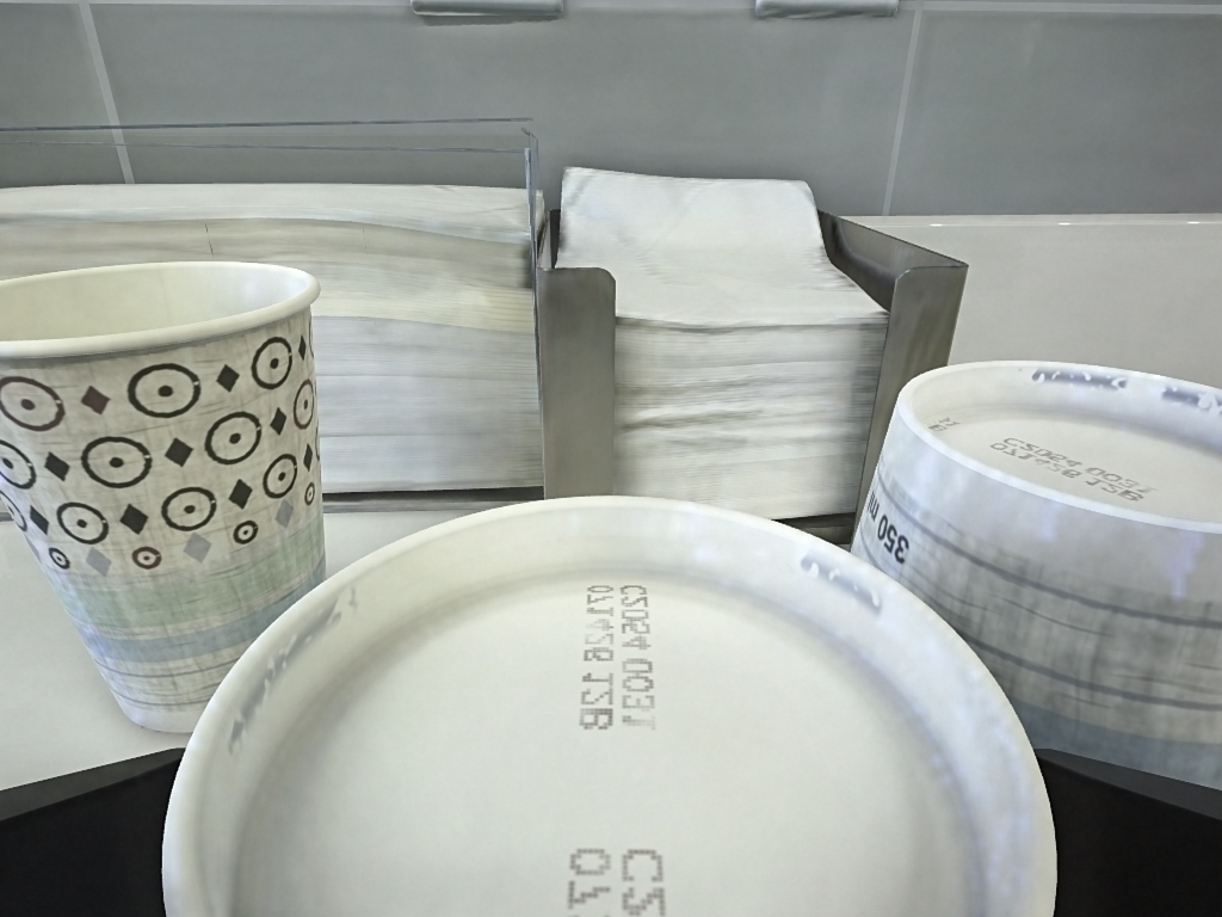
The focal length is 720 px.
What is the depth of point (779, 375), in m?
0.261
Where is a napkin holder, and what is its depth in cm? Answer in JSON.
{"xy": [587, 472], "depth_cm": 25.4}
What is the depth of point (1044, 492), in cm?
8.4
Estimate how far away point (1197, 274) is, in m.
0.410
